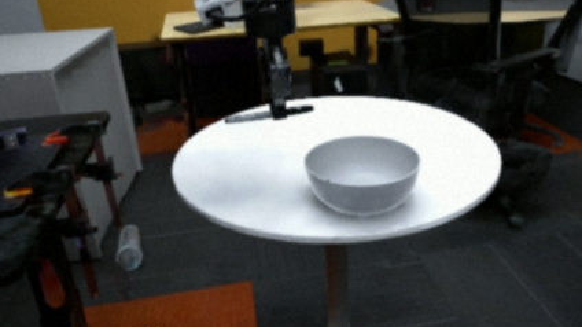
Please tell me the depth of the clear cup at (132, 258) as seen from the camera. Tell me briefly.
=> Roughly 189 cm.
Depth-wise, which is further back, the surface at (482, 121) or the bowl at (380, 188)? Tell me briefly.
=> The surface at (482, 121) is the more distant one.
Estimate the camera's range to the desk chair at (434, 19). Tell me briefly.
=> About 189 cm.
Depth ordering question: the surface at (444, 283) in front of the surface at (201, 220) relative to the camera? True or false?
=> True.
The surface at (113, 324) and the surface at (413, 239): which of them is farther from the lens? Tell me briefly.
=> The surface at (413, 239), by depth.
Estimate how far from the lens the surface at (390, 290) is. Tell me briefly.
=> That's 162 cm.
